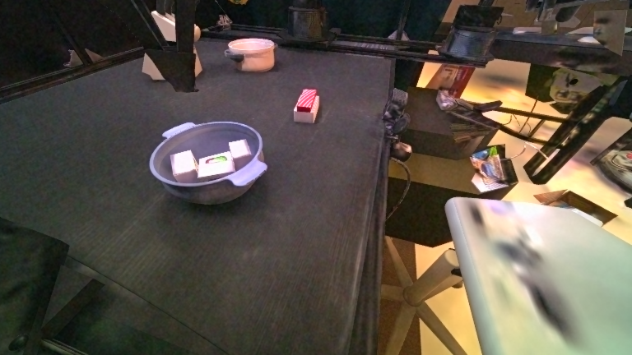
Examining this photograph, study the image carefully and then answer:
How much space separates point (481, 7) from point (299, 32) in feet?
1.732

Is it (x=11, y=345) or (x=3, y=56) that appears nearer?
(x=11, y=345)

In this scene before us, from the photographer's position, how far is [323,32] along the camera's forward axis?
29.32 inches

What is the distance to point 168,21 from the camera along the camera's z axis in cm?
42.8

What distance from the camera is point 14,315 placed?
0.466 ft

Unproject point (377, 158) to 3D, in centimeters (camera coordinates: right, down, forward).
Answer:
(9.3, -2.9, 32.1)

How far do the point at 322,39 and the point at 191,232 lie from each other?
0.730 m

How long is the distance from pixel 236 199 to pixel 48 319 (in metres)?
0.159

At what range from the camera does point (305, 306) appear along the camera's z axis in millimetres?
177

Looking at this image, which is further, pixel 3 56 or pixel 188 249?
pixel 3 56

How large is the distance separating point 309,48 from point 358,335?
2.724ft

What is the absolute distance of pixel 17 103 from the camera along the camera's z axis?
0.411 m

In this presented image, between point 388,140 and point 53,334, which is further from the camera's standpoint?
point 388,140

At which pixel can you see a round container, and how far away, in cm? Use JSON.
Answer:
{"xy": [245, 53], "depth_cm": 51.8}

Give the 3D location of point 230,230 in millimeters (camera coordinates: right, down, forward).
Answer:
(-91, 57, 227)

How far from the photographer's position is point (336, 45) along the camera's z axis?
2.379 feet

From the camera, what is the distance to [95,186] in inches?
10.49

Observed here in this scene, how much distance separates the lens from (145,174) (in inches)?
11.16
